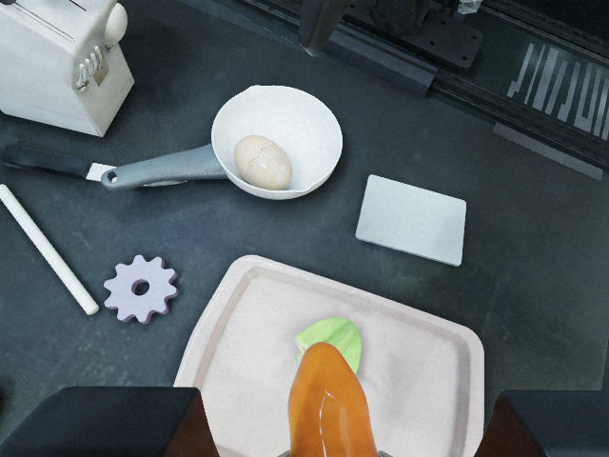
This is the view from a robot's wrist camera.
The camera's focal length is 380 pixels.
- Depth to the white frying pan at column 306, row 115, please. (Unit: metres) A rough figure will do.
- 0.38 m.
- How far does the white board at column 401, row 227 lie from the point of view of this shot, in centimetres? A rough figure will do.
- 34 cm.
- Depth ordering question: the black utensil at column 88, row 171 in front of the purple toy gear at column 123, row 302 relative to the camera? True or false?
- False.
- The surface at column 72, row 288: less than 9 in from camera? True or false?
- False.
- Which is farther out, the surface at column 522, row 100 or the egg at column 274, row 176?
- The surface at column 522, row 100.
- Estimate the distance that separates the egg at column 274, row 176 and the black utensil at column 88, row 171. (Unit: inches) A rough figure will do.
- 6 in.
